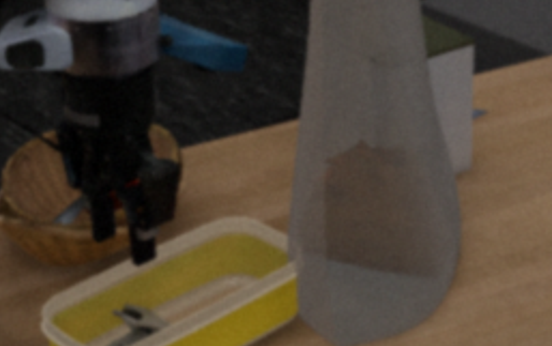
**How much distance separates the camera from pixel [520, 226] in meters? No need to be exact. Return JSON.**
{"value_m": 1.4}

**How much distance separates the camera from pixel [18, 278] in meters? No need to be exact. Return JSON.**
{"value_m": 1.4}

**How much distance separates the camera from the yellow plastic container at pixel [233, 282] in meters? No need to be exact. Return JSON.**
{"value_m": 1.3}

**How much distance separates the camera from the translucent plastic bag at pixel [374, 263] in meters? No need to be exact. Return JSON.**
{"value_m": 1.2}

